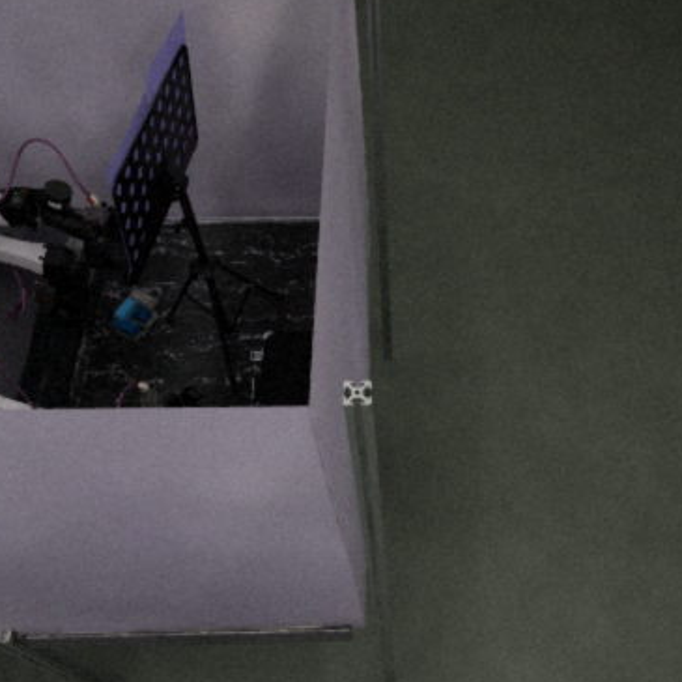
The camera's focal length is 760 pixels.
the depth at the surface at (114, 337)? Use a full sentence.
Seen from the camera, the surface at (114, 337) lies at a depth of 2.07 meters.

How far is the black music stand at pixel (163, 193) from me, looking through this camera? Use a full sentence.
Relative to the camera, the black music stand at pixel (163, 193) sits at a depth of 1.62 meters.

Is distance camera to the surface at (251, 232) smaller than 3 meters?
yep

The surface at (208, 303) and the surface at (139, 269): which of them is farther from the lens? Use a full sentence.
Of the two, the surface at (208, 303) and the surface at (139, 269), the farther is the surface at (208, 303).

The surface at (178, 273): more than 1.1 meters from the lens or not?
yep

Where along the depth axis is the surface at (113, 344), counting from the camera? Use a full sentence.
Measured from the camera, the surface at (113, 344) is 2.05 meters away.

What's the camera depth reading for the surface at (77, 354)? Use a full sentence.
Seen from the camera, the surface at (77, 354) lies at a depth of 2.06 meters.

